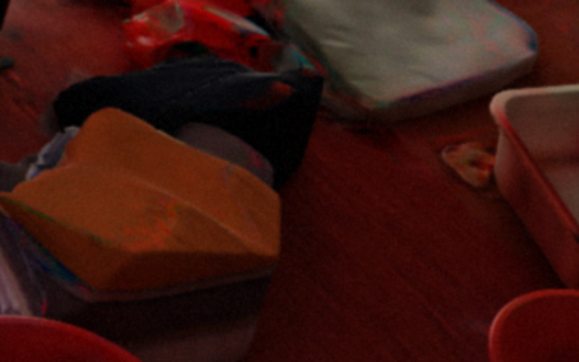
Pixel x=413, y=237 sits 3.85 m from the camera.
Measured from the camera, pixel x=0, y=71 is 3.88 m away.
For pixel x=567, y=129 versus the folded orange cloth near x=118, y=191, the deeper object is pixel x=567, y=129.
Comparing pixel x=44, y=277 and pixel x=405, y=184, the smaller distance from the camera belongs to pixel x=44, y=277.
